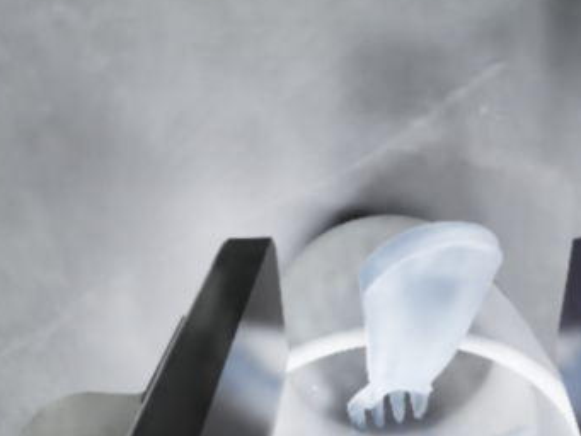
Q: Measure the spot at pixel <353, 24> to the blue plastic fork at <462, 261>, straight line. Give it in mm.
A: Straight line: 146 mm.
Q: Work out how far the blue plastic fork at <462, 261> is from the camera's viewpoint. Give it in mm.
A: The depth is 69 mm.
Q: The spot at pixel <271, 348> — depth? Give it in mm.
A: The spot at pixel <271, 348> sits about 72 mm away.
Q: Quick sanity check: the spot at pixel <500, 387> more than 400 mm out from the camera?
A: nope
Q: Which of the spot at pixel <297, 315> and the spot at pixel <26, 392> is the camera farther from?
A: The spot at pixel <26, 392> lies farther out.
Q: Say the depth of the spot at pixel <12, 338>. Give it in mm.
A: Its depth is about 240 mm.
